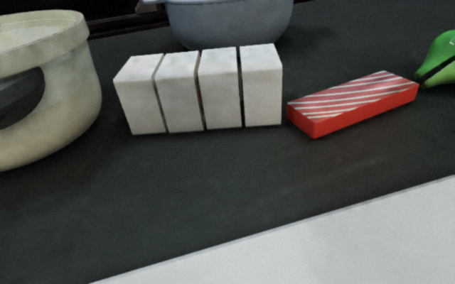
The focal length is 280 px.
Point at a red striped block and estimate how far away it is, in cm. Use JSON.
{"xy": [314, 108], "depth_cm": 15.4}
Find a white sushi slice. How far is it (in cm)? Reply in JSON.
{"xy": [222, 96], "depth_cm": 15.2}
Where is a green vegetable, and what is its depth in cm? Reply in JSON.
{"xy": [443, 76], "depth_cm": 17.0}
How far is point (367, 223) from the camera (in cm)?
9.9
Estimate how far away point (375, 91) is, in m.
0.163
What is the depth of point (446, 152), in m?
0.134
